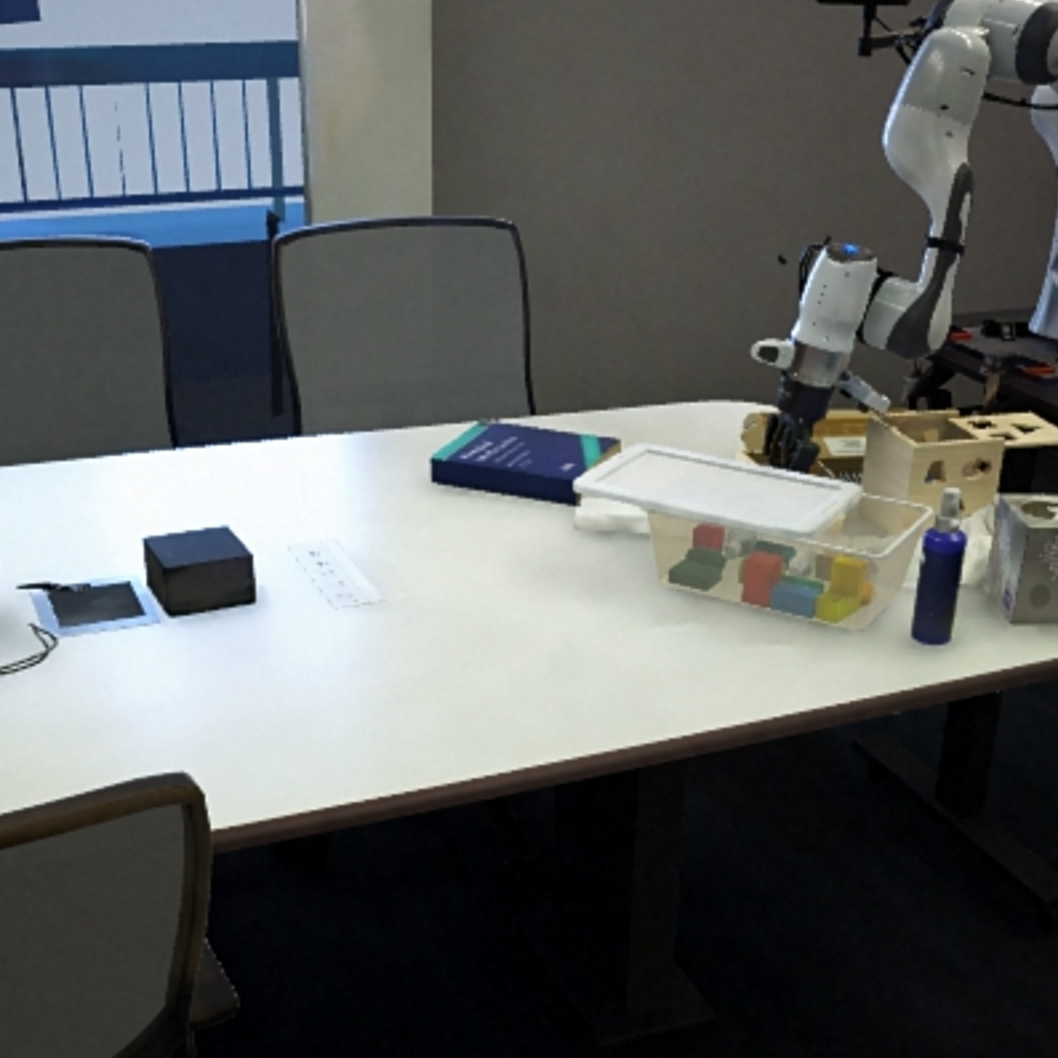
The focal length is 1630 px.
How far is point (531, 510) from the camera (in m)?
2.393
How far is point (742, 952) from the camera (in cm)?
269.5
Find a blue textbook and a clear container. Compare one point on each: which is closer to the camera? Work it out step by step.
Blue textbook: pixel (478, 451), depth ≈ 248.8 cm
Clear container: pixel (704, 560), depth ≈ 208.8 cm
Compare the depths: 208.8 < 248.8
Closer to the camera: clear container
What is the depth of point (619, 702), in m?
1.852
